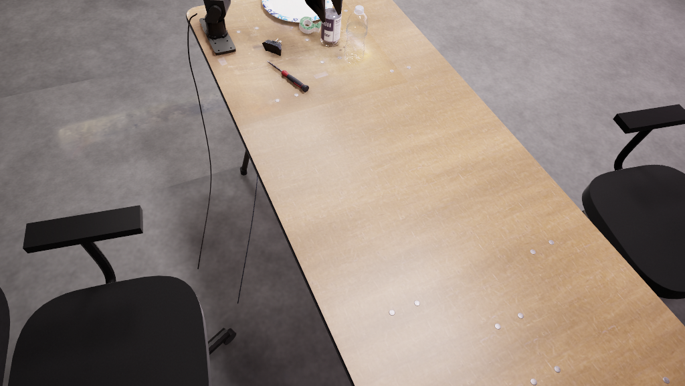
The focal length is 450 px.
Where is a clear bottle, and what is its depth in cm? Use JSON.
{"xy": [354, 46], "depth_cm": 142.5}
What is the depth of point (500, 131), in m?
1.354
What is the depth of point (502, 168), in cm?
126.6
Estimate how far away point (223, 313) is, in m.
1.712
